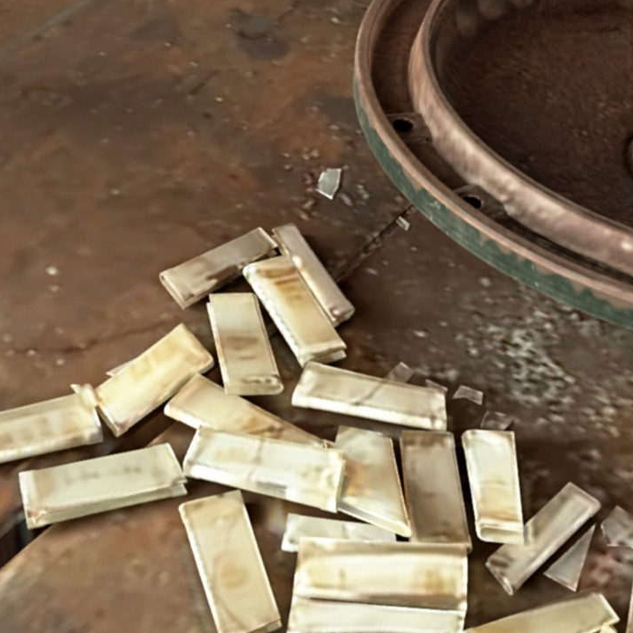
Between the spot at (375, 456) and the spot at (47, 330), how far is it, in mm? They're about 88 mm apart.
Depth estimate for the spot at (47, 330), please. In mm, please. Somewhere near 340 mm.
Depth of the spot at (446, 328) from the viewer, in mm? Somewhere near 359 mm.
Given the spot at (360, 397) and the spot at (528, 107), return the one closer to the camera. Going with the spot at (360, 397).
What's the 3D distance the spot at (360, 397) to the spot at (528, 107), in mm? It's about 115 mm.
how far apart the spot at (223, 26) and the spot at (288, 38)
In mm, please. I get 21 mm.
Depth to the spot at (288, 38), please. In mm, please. Approximately 449 mm.
